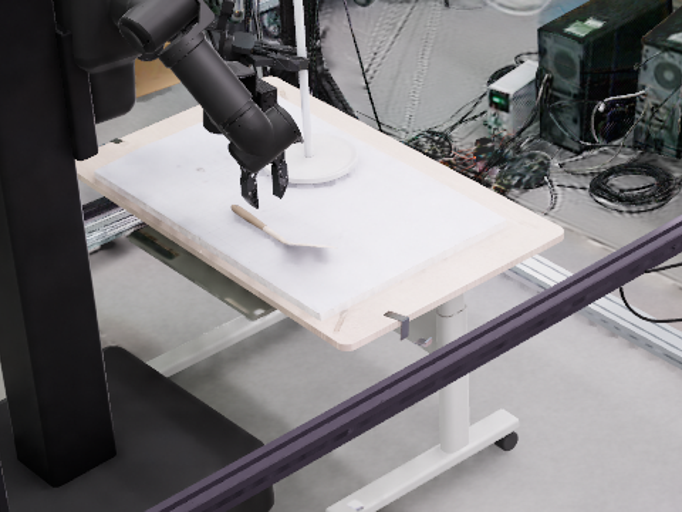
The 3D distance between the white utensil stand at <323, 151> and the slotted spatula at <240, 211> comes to 0.29 metres.
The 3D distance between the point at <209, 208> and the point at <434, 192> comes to 0.48 metres.
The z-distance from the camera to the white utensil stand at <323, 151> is 4.36 metres.
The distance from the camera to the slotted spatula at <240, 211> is 4.17 metres.
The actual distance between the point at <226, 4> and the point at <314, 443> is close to 1.44 metres.
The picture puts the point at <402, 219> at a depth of 4.14 metres.
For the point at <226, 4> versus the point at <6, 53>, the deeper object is the point at <226, 4>.
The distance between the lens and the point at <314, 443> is 2.96 metres.
